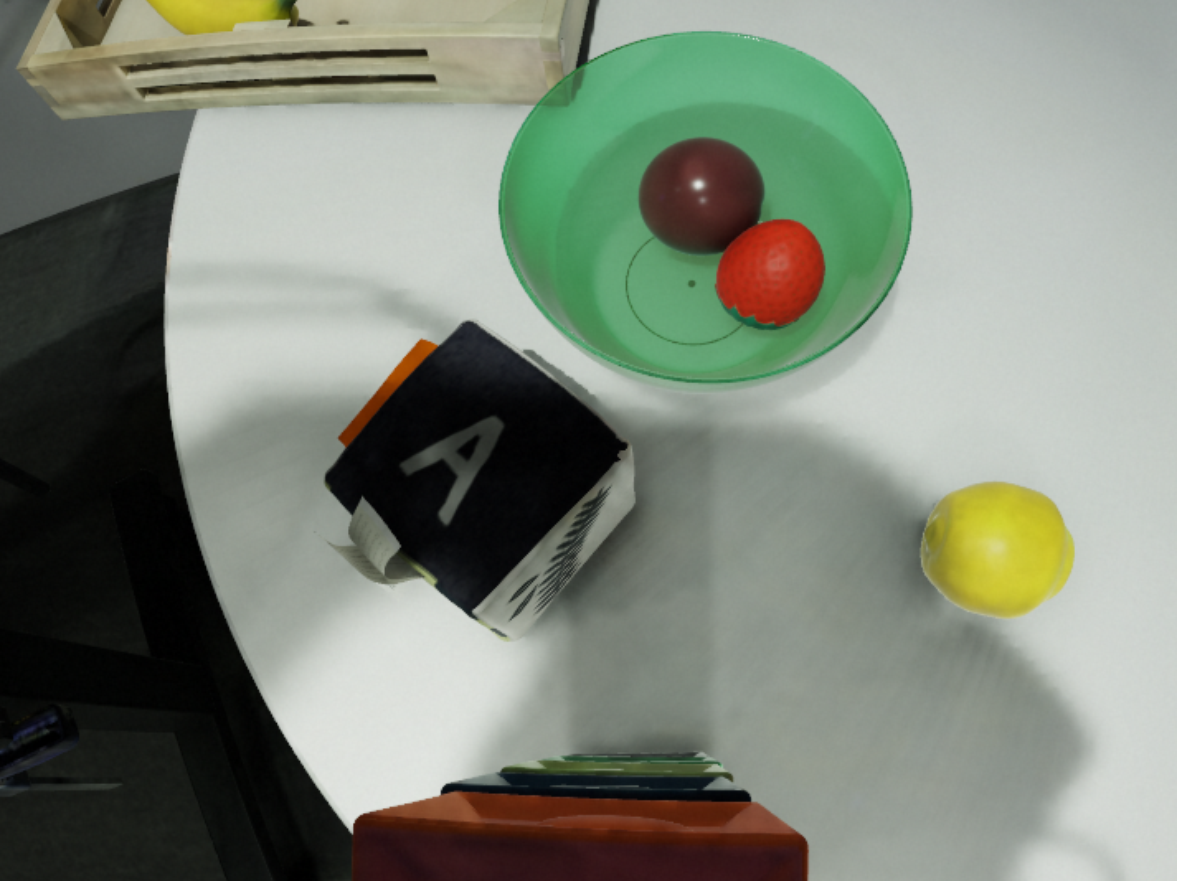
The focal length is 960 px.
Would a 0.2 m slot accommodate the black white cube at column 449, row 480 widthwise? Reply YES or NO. YES.
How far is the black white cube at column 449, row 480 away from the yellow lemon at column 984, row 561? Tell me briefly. About 0.191 m apart.
